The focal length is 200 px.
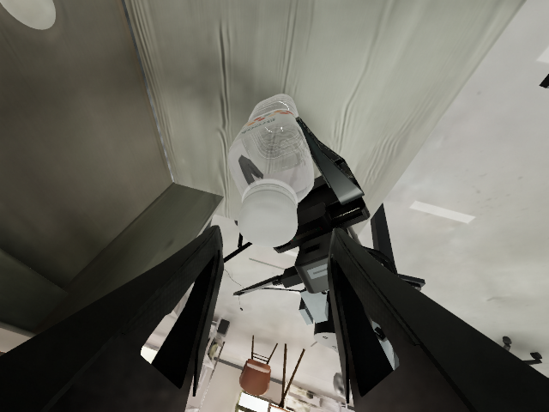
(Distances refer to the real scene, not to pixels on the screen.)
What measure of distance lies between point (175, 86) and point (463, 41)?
0.386 m

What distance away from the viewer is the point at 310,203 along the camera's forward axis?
21.3cm

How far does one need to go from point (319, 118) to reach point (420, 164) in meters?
0.980

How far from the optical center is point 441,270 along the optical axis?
1.488 metres

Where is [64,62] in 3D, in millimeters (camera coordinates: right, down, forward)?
(-243, -167, 234)

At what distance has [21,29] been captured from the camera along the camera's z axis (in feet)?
0.640

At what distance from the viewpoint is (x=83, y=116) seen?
0.268m

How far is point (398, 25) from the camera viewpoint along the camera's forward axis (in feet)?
0.730

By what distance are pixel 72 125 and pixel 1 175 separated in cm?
9.0

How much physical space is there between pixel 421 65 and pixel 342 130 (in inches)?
4.42

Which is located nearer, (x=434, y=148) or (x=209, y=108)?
(x=209, y=108)

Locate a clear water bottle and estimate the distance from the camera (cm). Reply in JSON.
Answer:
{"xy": [264, 144], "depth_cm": 13.1}

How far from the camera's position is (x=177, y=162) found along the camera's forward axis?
44.5cm

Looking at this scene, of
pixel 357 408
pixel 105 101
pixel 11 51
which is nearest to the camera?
pixel 357 408

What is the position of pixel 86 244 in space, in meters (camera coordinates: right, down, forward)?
(-0.300, 0.061, 0.321)

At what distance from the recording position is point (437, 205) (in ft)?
3.763

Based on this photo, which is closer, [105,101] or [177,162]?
[105,101]

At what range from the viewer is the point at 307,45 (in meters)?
0.254
